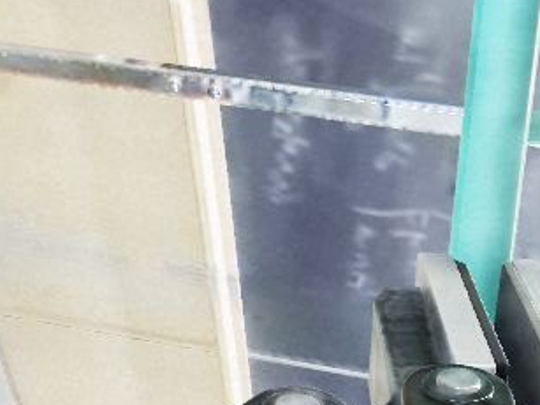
Out of the surface at column 440, row 67 and the clothes rack at column 335, row 97, closest to the camera is the clothes rack at column 335, row 97.
The estimated depth of the surface at column 264, row 58 from the camera is two hundred four centimetres.
Of the surface at column 299, row 95 and the surface at column 510, row 20, the camera is farther from the surface at column 299, row 95.
The estimated depth of the surface at column 423, row 286 from the camera is sixteen centimetres.
In this photo, of the surface at column 322, row 150 and the surface at column 537, row 346, the more distant one is the surface at column 322, row 150.
